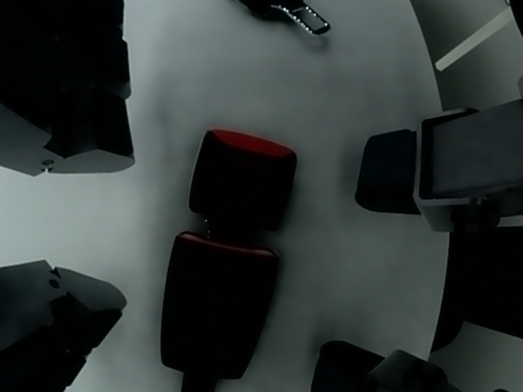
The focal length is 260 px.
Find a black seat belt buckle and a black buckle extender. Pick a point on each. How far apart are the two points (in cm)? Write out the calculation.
Black seat belt buckle: pixel (231, 288), depth ≈ 11.0 cm
Black buckle extender: pixel (227, 199), depth ≈ 11.9 cm
Difference in the image plane ≈ 3.9 cm
Depth difference = 11.9 - 11.0 = 0.9 cm
Total distance = √(difference in the image plane² + depth difference²) = √(3.9² + 0.9²) = 4.0 cm
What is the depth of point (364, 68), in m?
0.164
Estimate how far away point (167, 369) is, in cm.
13.5
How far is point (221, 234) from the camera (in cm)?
13.0
